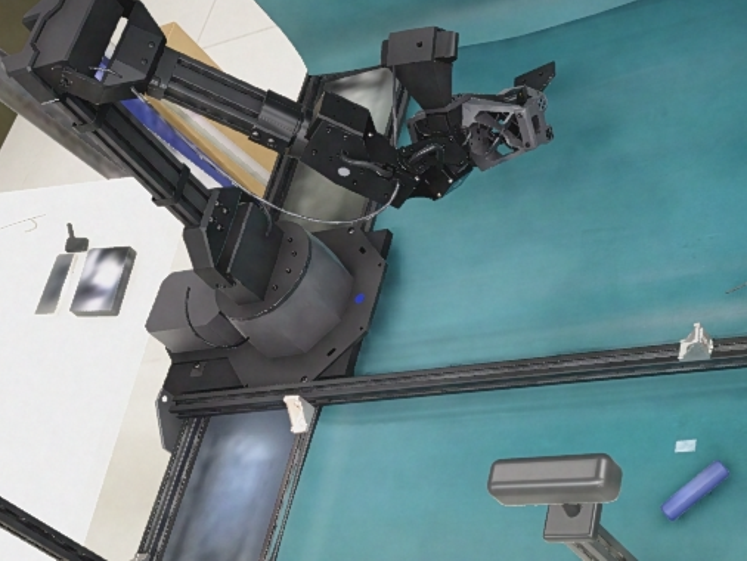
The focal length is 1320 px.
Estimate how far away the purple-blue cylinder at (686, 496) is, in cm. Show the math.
Physical size ≈ 6.2 cm
Edge pixels: (664, 515), (724, 466)
Size in pixels = √((724 − 664)² + (515 − 466)²) = 77 px
Distance from the camera = focal length × physical size / size in pixels = 1320 × 6.2 / 77 = 106.3 cm
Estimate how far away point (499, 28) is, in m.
1.552
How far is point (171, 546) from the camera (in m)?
1.377
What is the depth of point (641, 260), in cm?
124.5
